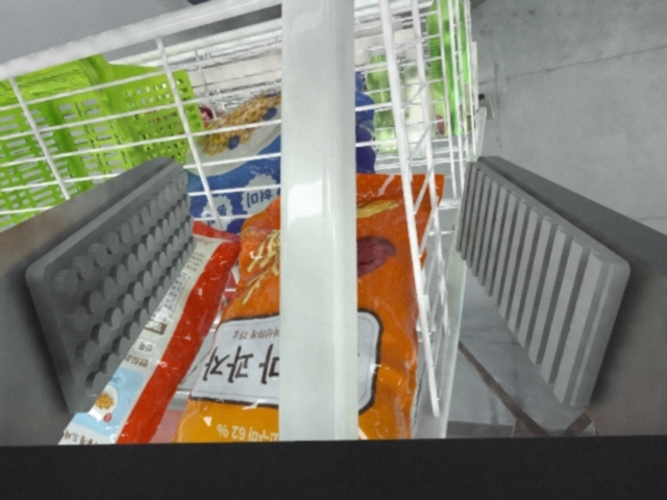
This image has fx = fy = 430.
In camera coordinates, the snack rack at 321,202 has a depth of 10.0 cm.
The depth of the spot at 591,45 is 96.5 cm.
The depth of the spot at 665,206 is 106.3 cm.
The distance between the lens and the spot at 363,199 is 29.6 cm.
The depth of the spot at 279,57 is 81.5 cm.
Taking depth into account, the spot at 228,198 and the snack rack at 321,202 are 34.4 cm apart.
